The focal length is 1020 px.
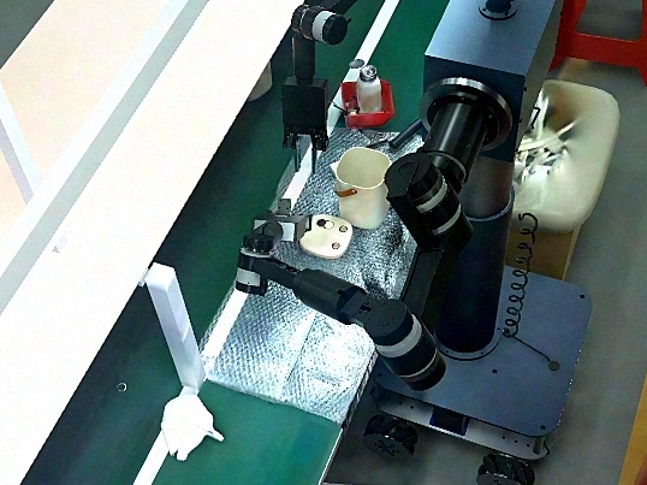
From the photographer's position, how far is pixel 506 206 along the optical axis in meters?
2.269

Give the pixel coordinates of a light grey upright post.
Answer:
[178, 319]

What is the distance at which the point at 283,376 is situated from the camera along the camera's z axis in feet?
6.983

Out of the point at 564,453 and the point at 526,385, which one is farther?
the point at 564,453

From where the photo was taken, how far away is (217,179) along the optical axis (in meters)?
2.496

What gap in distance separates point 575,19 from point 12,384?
2.473 m

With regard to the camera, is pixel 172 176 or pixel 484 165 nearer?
pixel 172 176

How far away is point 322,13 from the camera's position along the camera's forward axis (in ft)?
6.669

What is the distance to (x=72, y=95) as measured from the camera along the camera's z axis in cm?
210.8

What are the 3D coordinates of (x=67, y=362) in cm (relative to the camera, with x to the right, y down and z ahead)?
(-43.8, 20.6, 172.0)

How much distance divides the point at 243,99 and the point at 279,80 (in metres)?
0.634

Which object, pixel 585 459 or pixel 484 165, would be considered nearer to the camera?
pixel 484 165

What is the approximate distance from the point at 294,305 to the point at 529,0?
80.7 centimetres

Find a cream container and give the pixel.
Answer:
(363, 169)

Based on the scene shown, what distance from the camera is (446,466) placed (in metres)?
2.811

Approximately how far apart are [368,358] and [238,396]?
0.283m

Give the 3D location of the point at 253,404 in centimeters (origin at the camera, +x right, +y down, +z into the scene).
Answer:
(-14.6, 33.7, 210.9)

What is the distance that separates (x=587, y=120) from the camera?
115.39 inches

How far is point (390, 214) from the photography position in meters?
2.381
